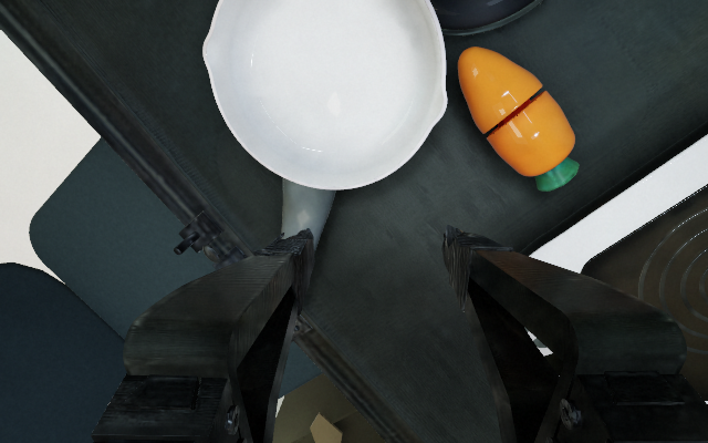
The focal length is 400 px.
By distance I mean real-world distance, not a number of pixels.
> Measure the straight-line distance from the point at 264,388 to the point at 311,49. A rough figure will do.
Roughly 18 cm
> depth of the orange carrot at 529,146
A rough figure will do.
Roughly 19 cm
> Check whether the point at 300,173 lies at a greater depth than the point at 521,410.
Yep
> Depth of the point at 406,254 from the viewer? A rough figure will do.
Roughly 26 cm
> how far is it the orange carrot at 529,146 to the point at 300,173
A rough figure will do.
Roughly 12 cm
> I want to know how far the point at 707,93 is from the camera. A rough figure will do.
Roughly 20 cm
